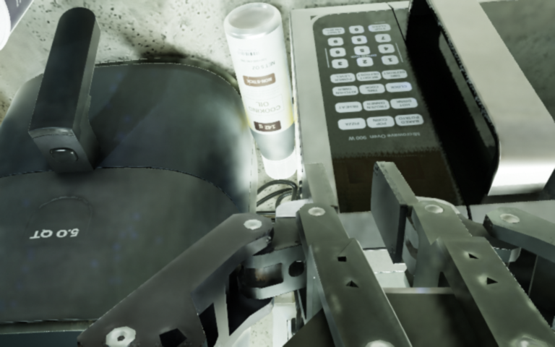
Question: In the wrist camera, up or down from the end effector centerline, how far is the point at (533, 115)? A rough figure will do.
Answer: That's 1 centimetre up, gripper frame.

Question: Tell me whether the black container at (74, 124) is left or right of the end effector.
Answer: I'd say left.

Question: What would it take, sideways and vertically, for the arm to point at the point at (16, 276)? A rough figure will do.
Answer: It needs 20 centimetres left and 11 centimetres down.

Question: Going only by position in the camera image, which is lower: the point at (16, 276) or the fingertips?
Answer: In the camera image, the point at (16, 276) appears lower than the fingertips.

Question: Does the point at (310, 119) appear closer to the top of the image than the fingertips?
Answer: Yes.

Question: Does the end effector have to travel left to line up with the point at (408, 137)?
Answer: No.

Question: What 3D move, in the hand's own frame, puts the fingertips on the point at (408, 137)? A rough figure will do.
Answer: Move the gripper 6 centimetres right, 2 centimetres down and 11 centimetres forward.

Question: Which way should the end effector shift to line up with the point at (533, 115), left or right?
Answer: My answer: right.

